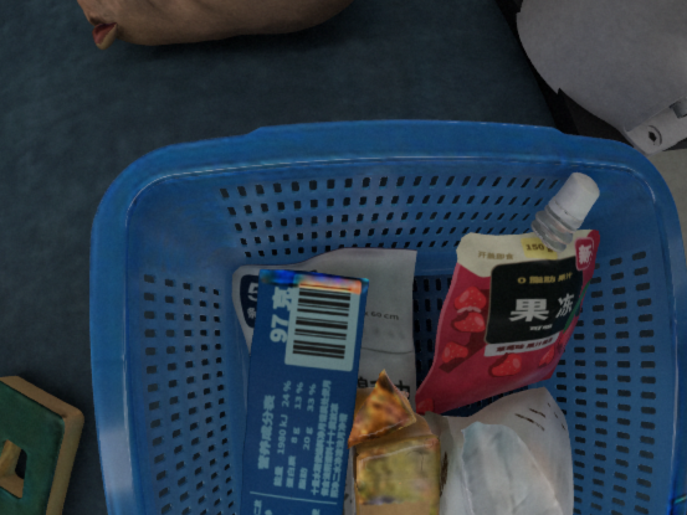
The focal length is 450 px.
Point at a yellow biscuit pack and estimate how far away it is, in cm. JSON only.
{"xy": [393, 464], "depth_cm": 18.0}
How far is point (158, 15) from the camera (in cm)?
21.9
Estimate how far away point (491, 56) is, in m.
0.285
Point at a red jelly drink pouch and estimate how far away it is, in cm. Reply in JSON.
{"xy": [501, 303], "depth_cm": 20.0}
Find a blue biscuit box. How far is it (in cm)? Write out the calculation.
Position in the image: (291, 312)
Edge pixels: (242, 464), (346, 475)
Size in the image = √((346 - 242)² + (475 - 464)²) = 105 px
Physical size ≈ 4.6 cm
Distance = focal length × physical size / size in the image = 450 × 4.6 / 105 = 19.7 cm
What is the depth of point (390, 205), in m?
0.203
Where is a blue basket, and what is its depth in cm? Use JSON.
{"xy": [158, 231], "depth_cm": 18.4}
